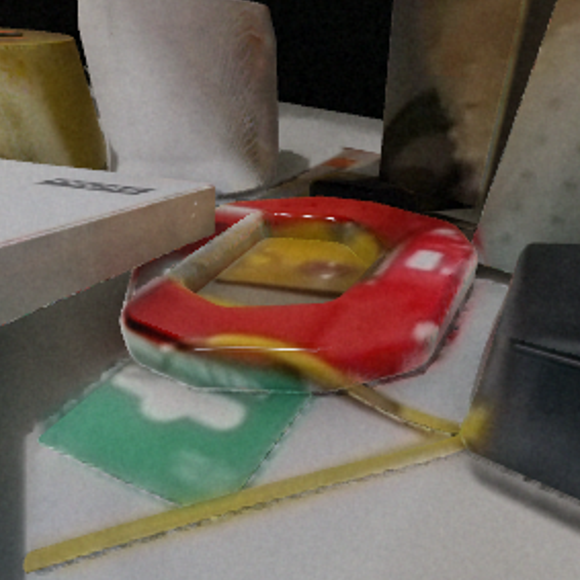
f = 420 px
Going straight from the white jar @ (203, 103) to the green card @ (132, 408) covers 9.7 cm.
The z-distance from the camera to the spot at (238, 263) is 10.2 cm.
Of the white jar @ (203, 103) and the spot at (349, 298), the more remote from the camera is the white jar @ (203, 103).
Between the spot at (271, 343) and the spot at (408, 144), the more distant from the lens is the spot at (408, 144).
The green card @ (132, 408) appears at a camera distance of 6.8 cm.
